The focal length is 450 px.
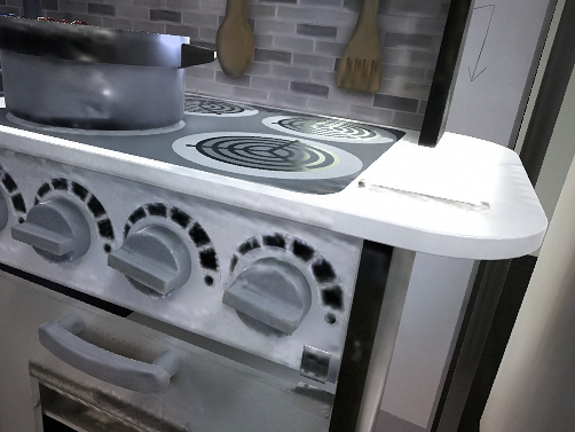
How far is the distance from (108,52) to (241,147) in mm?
94

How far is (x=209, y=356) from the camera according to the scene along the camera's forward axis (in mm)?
273

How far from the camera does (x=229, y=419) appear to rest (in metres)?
0.278

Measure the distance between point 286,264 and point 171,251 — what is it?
0.205ft

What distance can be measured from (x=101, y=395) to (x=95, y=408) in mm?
29

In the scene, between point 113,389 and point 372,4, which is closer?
point 113,389

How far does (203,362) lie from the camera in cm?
27.3

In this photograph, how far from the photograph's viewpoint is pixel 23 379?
0.357 m

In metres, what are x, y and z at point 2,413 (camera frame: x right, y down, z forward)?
(-0.243, 0.168, 0.384)

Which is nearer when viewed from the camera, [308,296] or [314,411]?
[308,296]

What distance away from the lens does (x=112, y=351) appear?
30.4 centimetres

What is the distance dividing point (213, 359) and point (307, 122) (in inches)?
9.17

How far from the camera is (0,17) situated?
0.862ft

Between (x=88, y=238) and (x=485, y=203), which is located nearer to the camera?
(x=485, y=203)

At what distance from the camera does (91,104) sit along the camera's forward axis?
272mm

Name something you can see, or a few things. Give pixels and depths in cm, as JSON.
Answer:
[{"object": "thin strip", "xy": [472, 204], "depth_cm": 21.0}, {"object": "hob knob", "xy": [61, 228], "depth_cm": 26.5}, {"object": "wooden utensil", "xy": [359, 56], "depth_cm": 43.3}, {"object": "grey pot", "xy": [73, 65], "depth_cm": 26.3}]

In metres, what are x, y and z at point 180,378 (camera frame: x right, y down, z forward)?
(-0.068, 0.103, 0.285)

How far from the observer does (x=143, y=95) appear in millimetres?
286
